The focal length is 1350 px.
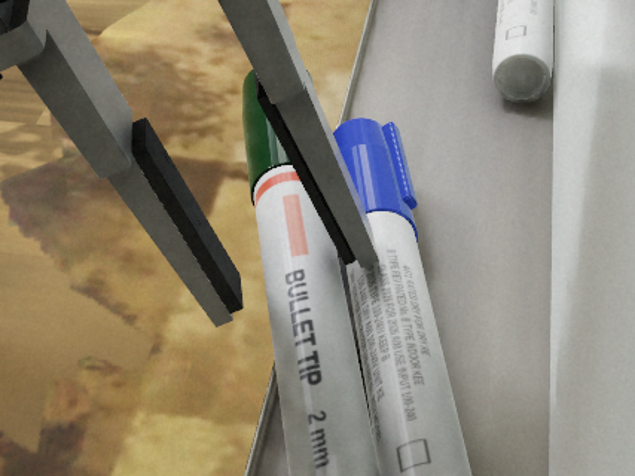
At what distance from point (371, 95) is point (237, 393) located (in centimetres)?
112.2

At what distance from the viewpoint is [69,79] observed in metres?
0.242

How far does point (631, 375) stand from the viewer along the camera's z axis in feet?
0.501

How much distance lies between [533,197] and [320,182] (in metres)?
0.088

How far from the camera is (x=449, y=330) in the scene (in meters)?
0.292

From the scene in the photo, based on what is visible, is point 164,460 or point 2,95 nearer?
point 164,460

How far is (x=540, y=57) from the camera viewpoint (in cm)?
36.3

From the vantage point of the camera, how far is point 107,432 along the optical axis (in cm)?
142.1

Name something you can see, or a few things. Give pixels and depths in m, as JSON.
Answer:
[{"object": "marker", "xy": [512, 48], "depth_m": 0.365}]

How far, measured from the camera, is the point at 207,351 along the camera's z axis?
5.014 ft

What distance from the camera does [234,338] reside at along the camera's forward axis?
1.548m

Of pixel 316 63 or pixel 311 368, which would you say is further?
pixel 316 63

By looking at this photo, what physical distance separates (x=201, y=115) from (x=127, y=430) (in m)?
0.655

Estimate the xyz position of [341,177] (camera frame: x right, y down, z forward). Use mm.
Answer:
(5, -12, 265)

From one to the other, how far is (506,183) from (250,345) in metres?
1.212

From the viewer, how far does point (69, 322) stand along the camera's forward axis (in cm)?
156.7

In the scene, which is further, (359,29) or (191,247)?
(359,29)

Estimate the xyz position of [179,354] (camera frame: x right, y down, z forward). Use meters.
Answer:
(-0.157, 0.132, 1.523)
